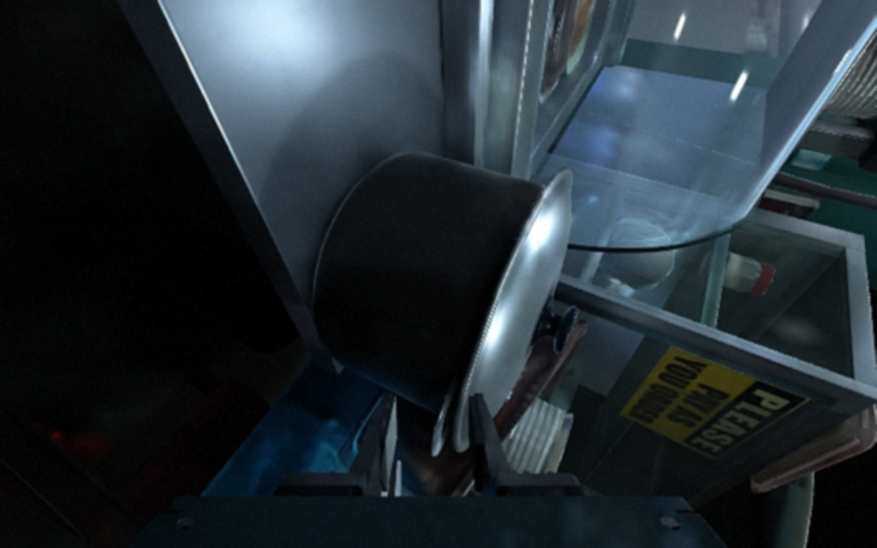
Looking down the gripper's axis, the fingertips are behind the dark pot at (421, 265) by 7.0 inches.
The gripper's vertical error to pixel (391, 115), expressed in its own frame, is 8.0 inches up.
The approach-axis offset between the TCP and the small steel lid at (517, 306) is 5.9 inches.
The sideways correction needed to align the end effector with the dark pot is 0.5 inches left.
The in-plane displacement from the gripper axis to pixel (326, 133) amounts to 4.0 inches left and 6.7 inches up.
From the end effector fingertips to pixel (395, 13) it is 15.6 inches.
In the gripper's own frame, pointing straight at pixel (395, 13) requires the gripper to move up.
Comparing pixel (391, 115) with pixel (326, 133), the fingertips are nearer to pixel (326, 133).
